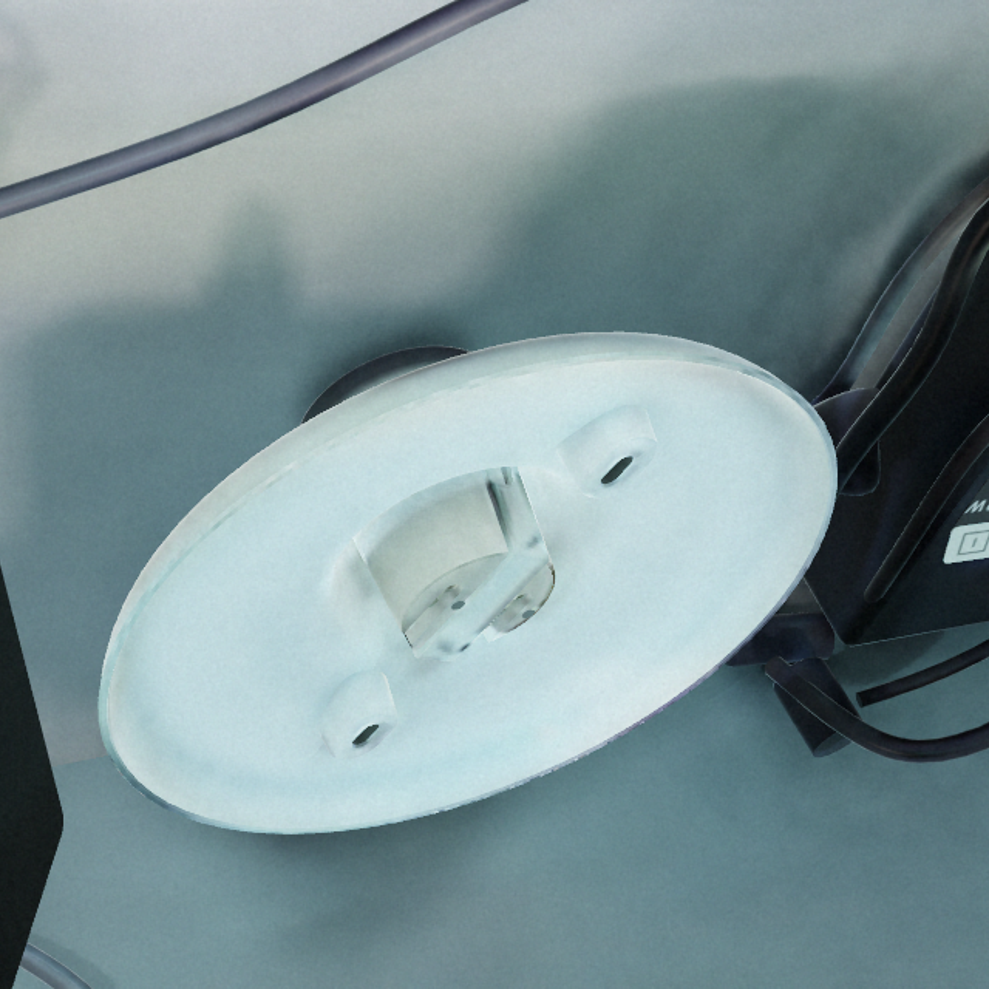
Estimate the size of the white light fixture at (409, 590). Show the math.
True size: about 14.2 cm
Endpoints: (104, 744), (801, 395)
Size in the image = sqrt((801 - 104)^2 + (744 - 395)^2) = 779 px
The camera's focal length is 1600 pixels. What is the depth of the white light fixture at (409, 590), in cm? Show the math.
Depth = focal length * true size / size in the image = 1600 * 14.2 / 779 = 29.2 cm
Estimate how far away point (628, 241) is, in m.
0.31
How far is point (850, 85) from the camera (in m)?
0.30
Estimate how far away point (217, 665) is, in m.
0.29
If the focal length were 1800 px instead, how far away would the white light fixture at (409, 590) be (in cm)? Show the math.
Depth = focal length * true size / size in the image = 1800 * 14.2 / 779 = 32.8 cm
